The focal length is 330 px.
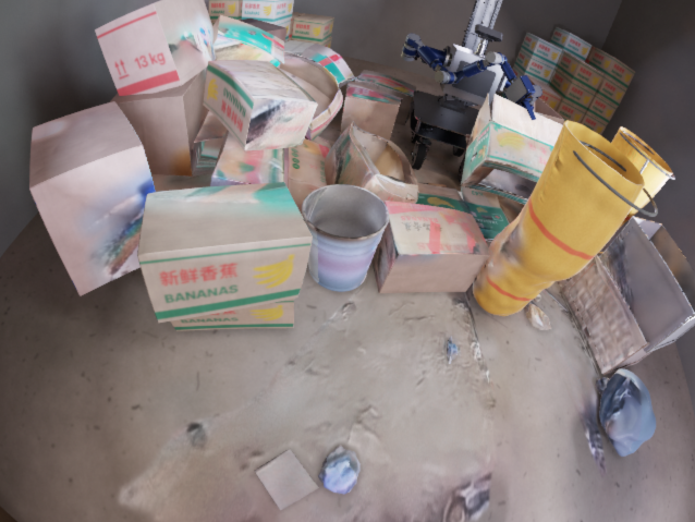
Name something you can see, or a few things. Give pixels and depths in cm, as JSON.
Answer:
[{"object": "large banana box", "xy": [267, 122], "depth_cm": 106.6}, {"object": "white box", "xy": [138, 59], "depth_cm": 95.5}, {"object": "pale cardboard box", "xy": [83, 217], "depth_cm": 68.9}, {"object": "open rectangular box", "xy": [651, 265], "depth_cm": 99.6}]

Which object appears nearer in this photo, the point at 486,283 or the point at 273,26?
the point at 486,283

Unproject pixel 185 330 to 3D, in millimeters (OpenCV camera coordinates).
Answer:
(-553, 235, 1035)

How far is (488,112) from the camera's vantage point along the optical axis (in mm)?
1212

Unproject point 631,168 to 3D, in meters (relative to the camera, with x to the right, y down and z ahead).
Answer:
(0.935, -0.315, 0.796)

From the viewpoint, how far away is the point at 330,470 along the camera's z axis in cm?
82.9

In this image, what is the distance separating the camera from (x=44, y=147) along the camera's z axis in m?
0.624

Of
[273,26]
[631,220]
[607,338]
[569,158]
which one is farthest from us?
[273,26]

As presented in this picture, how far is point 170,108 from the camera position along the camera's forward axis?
1.106 m

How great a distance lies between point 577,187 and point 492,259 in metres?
0.462

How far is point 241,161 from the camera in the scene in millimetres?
1066

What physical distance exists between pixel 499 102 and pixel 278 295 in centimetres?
114.7

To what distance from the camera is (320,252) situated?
43.95 inches

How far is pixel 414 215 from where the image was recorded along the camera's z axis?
1.235 metres

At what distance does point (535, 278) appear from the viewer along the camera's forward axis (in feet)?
3.406

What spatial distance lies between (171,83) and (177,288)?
0.874 m

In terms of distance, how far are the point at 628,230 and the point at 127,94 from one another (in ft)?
7.300

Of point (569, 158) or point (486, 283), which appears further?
point (486, 283)
